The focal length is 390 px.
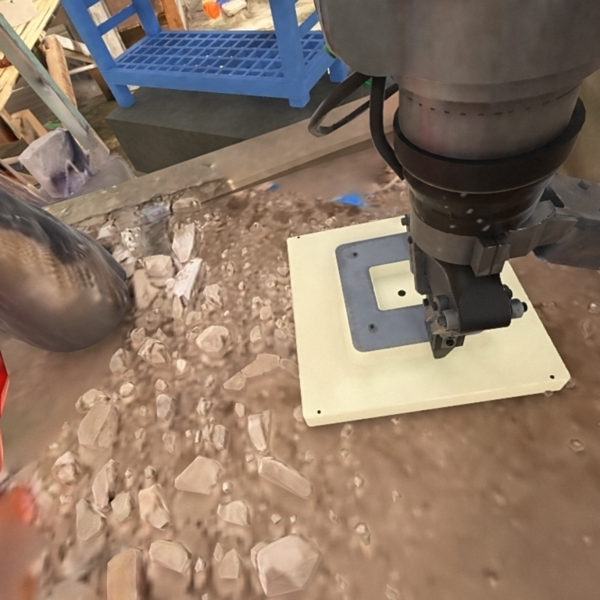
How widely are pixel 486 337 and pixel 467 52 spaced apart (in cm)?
24.5

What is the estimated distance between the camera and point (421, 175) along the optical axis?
0.500 feet

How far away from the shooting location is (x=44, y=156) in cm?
79.6

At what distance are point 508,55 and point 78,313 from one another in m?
0.373

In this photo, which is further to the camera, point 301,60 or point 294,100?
point 294,100

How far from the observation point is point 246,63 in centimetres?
60.8

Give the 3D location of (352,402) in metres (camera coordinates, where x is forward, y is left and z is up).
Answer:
(0.304, -0.041, -0.080)

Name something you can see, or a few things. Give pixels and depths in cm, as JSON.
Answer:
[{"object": "blue plastic rack", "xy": [307, 56], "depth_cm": 57.6}, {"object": "green wooden beam", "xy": [33, 66], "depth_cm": 75.2}]

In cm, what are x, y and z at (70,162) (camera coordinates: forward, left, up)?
(84.0, 49.1, 29.4)

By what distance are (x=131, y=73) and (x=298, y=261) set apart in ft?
1.684

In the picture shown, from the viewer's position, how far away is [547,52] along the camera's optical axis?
0.342 ft

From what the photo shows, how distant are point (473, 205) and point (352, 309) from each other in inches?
7.36

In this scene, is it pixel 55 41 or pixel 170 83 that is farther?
pixel 55 41

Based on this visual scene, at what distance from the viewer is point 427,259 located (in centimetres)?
23.8

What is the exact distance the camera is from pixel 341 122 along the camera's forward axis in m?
0.239

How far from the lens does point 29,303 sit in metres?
0.334

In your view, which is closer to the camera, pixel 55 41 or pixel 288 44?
pixel 288 44

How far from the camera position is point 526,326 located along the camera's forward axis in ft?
1.031
